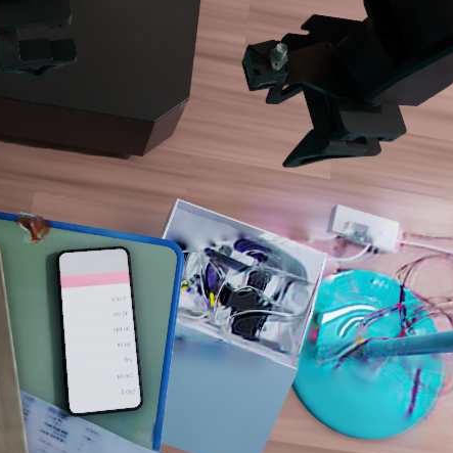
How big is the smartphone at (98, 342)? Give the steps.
True size ≈ 16.3 cm
Opposite edges: (90, 248), (105, 414)
Apparent size = √((105 − 90)² + (414 − 248)²) = 167 px
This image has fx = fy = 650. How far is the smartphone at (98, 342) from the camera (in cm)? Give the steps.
Depth = focal length × true size / apparent size = 650 × 16.3 / 167 = 63.4 cm
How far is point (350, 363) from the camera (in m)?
1.40
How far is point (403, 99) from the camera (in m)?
0.47
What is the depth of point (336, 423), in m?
1.39
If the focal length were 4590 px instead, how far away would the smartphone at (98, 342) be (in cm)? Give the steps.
Depth = focal length × true size / apparent size = 4590 × 16.3 / 167 = 448.0 cm
